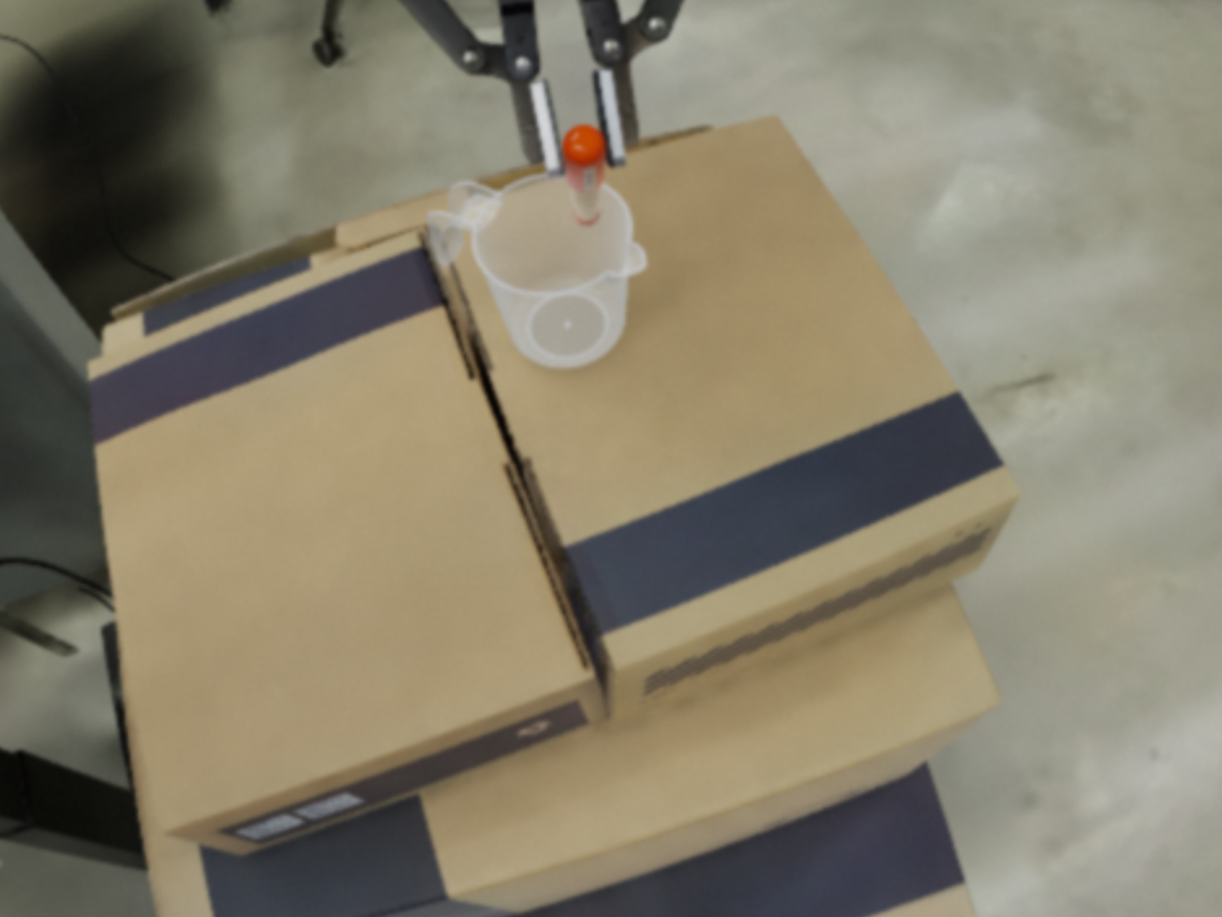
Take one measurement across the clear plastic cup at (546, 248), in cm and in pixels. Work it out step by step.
Real size ≈ 10.5 cm
Edges: (493, 190), (622, 331)
Size in pixels = √((622 − 493)² + (331 − 190)²) = 191 px
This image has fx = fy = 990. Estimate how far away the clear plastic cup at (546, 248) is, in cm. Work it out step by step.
Distance = focal length × real size ÷ size in pixels = 990 × 10.5 ÷ 191 = 54.4 cm
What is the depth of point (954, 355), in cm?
141.2
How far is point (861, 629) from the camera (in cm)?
59.6
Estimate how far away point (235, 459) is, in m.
0.538
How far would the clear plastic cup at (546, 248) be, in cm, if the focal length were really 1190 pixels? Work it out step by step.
Distance = focal length × real size ÷ size in pixels = 1190 × 10.5 ÷ 191 = 65.4 cm
